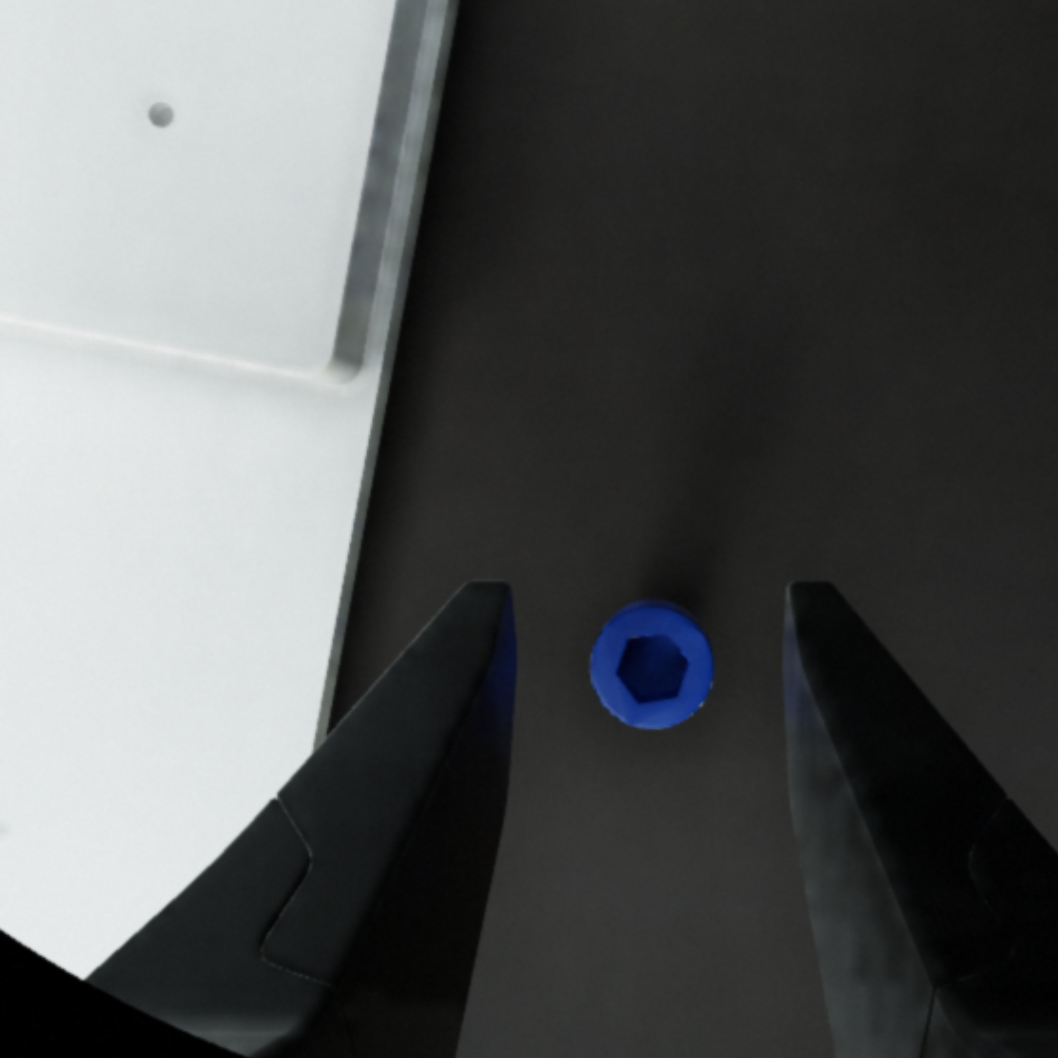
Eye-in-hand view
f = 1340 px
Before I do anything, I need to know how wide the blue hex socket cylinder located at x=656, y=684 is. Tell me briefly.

Just about 1.3 cm.

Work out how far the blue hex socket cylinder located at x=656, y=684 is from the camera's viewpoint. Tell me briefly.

About 14.2 cm.

